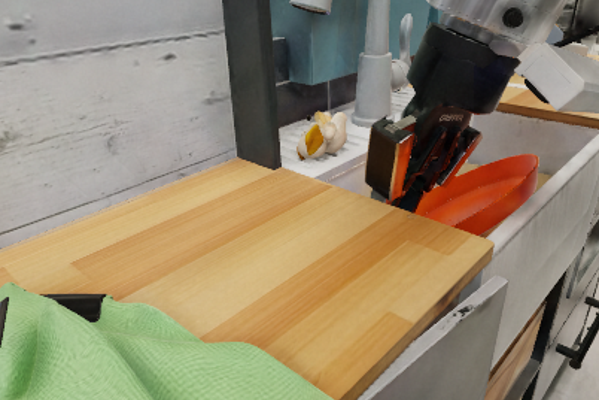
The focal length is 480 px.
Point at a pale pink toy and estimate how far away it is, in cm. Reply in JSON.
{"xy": [333, 138], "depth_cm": 44.7}
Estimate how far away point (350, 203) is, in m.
0.376
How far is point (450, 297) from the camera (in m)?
0.284
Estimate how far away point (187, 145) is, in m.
0.422
